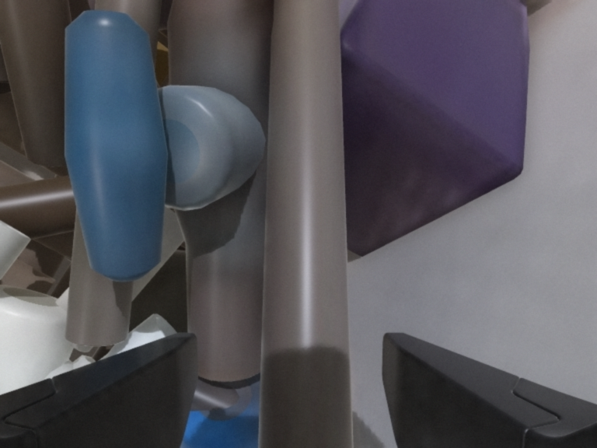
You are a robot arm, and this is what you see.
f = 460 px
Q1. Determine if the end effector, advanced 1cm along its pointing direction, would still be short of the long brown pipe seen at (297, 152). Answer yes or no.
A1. Yes.

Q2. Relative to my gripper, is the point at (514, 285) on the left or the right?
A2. Right.

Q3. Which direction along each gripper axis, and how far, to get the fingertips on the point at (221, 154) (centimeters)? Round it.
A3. Left by 2cm, up by 4cm, forward by 2cm.

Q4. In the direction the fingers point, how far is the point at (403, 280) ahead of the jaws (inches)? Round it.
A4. Approx. 3in.

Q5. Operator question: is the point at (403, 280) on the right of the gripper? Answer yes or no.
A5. Yes.

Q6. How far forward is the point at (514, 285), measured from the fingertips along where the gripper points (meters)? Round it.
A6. Approx. 0.04m.

